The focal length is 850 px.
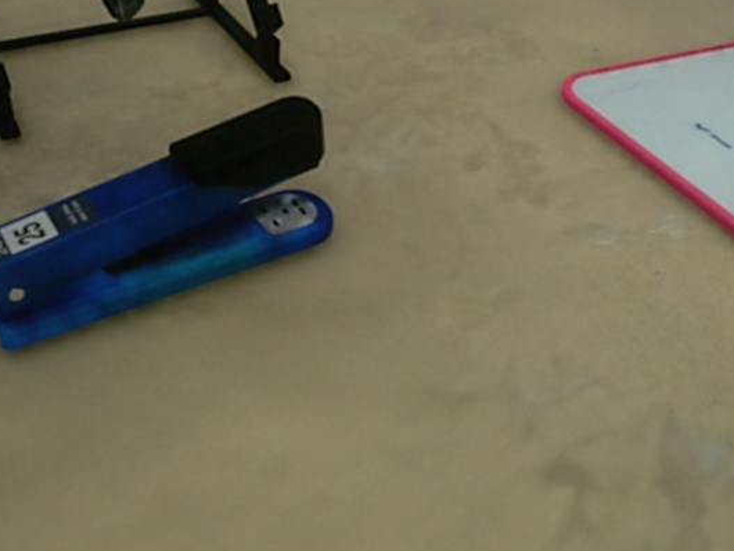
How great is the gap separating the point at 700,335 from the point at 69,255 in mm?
247

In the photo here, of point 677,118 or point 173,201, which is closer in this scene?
point 173,201

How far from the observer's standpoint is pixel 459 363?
1.075 feet

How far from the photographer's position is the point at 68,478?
27.0 cm

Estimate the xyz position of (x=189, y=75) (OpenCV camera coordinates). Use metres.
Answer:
(-0.102, -0.114, 0.477)

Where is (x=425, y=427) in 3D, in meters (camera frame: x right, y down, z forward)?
(0.020, 0.053, 0.302)

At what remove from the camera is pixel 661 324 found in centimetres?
35.6

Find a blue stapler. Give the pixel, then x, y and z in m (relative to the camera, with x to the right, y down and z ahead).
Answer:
(187, 195), at (-0.068, -0.030, 0.318)

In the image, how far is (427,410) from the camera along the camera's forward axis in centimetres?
30.8

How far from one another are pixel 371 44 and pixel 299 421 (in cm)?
29.8

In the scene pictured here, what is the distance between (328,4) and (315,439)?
0.359m

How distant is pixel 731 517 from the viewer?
0.288 meters

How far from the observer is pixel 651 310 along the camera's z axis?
14.23 inches

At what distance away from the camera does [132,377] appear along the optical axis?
30.5cm

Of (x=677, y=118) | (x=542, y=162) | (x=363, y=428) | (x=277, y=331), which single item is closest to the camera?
(x=363, y=428)

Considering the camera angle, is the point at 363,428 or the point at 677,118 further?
the point at 677,118

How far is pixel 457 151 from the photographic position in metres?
0.441

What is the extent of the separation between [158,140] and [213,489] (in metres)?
0.212
